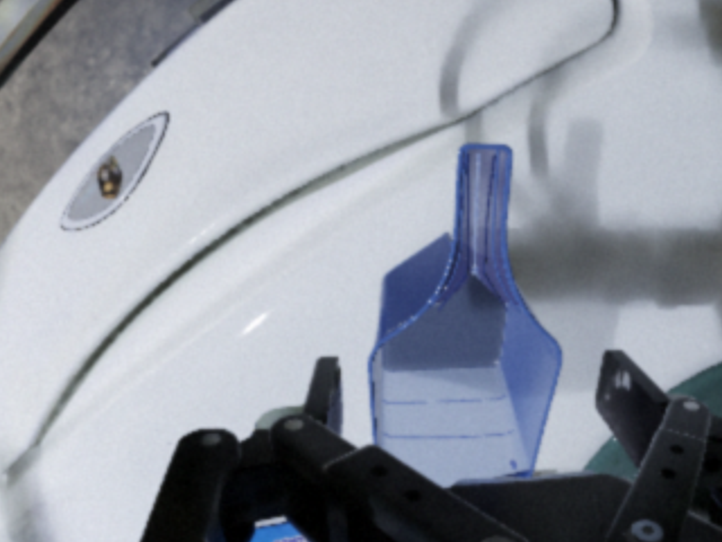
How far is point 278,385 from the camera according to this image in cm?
24.3

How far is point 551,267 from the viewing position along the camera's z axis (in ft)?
0.700

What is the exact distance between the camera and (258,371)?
24.0 cm

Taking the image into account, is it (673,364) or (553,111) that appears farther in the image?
(673,364)

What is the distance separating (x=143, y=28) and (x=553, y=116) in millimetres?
1118

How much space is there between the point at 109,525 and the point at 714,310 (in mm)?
401

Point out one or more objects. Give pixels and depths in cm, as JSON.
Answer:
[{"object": "washing machine", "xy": [357, 25], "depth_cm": 21.9}, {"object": "blue scoop", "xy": [463, 414], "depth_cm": 21.1}]

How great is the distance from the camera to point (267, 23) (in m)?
0.237

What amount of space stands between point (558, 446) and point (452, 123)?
17.9 centimetres

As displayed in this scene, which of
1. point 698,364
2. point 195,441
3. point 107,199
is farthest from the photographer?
point 107,199

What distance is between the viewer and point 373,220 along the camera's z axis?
21.6 centimetres

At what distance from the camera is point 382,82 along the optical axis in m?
0.210

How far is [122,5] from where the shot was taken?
991 mm

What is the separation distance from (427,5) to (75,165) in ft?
0.717

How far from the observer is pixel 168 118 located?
24.9 cm

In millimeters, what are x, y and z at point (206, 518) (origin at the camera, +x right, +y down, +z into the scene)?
(-28, 43, 80)

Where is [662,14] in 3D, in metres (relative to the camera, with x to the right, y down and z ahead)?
(0.127, -0.118, 0.180)

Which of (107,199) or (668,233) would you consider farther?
(107,199)
